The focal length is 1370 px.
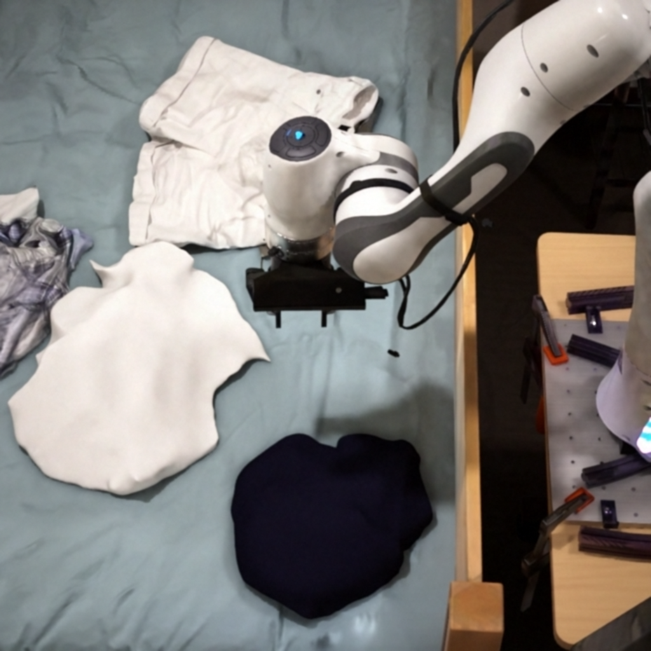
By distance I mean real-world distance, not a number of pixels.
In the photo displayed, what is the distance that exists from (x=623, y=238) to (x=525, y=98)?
818mm

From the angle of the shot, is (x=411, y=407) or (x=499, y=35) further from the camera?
(x=499, y=35)

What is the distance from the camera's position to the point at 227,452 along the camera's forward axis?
195.3 cm

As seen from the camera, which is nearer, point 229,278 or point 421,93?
point 229,278

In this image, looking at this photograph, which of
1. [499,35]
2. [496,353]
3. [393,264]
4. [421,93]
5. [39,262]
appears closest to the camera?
[393,264]

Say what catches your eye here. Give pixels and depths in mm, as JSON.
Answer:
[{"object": "dark navy clothing", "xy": [295, 544], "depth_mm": 1798}, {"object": "white clothing", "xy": [112, 405], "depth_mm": 1942}]

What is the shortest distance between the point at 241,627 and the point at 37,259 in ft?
2.225

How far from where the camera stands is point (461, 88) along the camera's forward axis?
7.175 ft

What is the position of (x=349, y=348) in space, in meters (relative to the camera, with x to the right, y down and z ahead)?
(0.037, 0.034, 2.073)

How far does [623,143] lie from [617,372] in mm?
1732

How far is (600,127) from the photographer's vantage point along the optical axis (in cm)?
349.6

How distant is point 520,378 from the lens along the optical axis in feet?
9.912

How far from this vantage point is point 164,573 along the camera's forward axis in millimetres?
1853

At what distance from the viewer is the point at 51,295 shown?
2.105m

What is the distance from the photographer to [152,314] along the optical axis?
203.7 cm

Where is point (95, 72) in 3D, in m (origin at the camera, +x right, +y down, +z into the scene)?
(-0.416, -0.457, 2.471)

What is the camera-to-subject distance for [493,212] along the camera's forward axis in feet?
10.891

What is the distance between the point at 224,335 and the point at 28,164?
520mm
